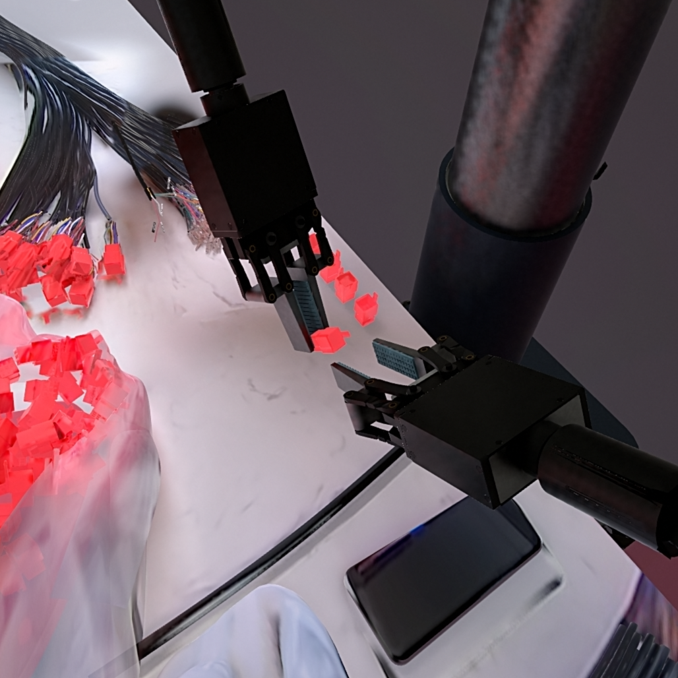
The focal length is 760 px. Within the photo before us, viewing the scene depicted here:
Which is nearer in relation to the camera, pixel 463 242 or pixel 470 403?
pixel 470 403

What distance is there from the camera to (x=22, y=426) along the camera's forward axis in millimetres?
625

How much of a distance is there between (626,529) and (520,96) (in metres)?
0.36

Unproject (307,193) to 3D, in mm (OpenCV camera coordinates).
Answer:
(-27, -126, 655)

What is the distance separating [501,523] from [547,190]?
29.7 centimetres

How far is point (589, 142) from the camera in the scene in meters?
0.64

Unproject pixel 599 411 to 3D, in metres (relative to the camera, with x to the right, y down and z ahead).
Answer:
(0.444, 0.123, 1.285)

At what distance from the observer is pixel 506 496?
18.71 inches

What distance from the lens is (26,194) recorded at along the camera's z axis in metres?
0.84

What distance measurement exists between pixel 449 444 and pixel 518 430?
4.4 cm

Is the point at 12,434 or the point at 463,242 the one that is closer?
the point at 12,434

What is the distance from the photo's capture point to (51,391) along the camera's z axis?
644 mm

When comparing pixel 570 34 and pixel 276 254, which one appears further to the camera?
pixel 276 254

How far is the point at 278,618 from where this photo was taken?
58.0 cm

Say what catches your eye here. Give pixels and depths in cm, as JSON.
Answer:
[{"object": "loose red housing", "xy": [330, 344], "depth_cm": 67.1}, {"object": "black smartphone", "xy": [487, 551], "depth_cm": 63.8}]

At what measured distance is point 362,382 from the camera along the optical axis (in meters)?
0.60

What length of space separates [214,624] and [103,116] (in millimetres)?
611

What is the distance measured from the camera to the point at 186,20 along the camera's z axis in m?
0.57
